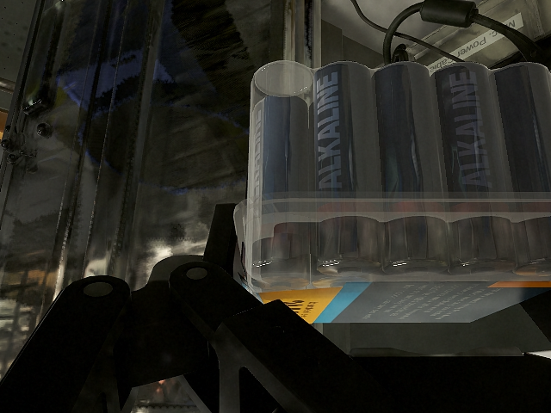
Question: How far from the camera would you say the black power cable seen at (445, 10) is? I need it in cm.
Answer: ~35.7 centimeters

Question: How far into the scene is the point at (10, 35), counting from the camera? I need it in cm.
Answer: ~98.0 centimeters

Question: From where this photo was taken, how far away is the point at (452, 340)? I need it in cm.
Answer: ~44.3 centimeters

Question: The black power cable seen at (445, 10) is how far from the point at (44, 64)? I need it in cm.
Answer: ~47.2 centimeters

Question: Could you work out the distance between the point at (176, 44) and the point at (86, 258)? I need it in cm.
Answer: ~21.2 centimeters

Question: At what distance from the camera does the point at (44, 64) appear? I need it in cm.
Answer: ~62.5 centimeters

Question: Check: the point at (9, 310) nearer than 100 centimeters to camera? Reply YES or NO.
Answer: YES

